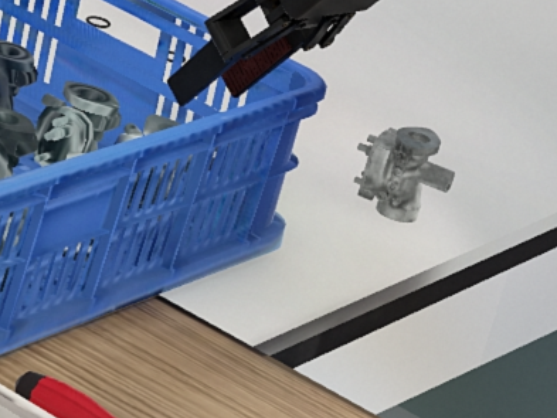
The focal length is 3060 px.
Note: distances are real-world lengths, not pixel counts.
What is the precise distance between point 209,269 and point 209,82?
0.462 feet

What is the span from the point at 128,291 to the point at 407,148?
0.353 m

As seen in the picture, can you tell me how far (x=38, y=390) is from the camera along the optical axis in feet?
6.507

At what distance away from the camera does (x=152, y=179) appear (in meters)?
2.133

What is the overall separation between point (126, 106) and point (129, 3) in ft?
0.280

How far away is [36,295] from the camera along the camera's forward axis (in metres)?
2.079

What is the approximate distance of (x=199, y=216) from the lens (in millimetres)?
2216

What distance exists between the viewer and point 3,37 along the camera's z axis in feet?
8.051

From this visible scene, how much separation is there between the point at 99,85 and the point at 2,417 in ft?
2.401

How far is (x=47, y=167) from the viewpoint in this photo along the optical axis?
6.577 feet

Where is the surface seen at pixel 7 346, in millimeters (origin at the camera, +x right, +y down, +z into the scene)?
(-183, 93, 2062)

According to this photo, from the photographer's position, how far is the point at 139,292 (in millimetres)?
2179

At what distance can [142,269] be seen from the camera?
2186 millimetres

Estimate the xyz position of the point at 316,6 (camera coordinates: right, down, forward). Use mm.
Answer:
(27, -141, 2136)

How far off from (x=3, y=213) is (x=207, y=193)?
0.869 feet

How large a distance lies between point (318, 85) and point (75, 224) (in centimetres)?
27.1

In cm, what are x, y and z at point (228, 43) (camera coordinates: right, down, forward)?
(-3.5, -11.7, 216.7)

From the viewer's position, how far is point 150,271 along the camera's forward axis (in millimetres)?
2194
